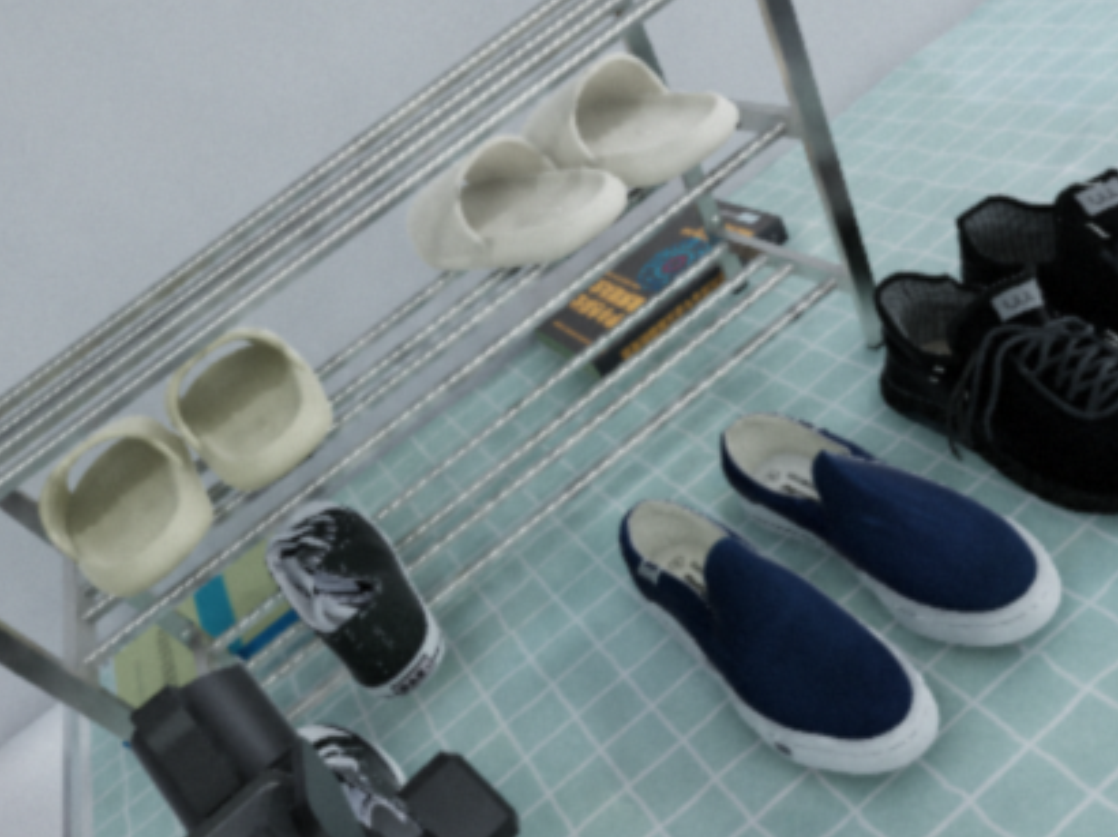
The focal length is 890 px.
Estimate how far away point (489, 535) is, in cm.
84.7
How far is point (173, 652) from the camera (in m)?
0.920
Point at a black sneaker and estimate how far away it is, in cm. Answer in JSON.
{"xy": [1105, 445], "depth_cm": 54.9}
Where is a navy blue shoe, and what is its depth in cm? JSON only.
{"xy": [988, 579], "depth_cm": 52.4}
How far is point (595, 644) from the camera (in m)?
0.694
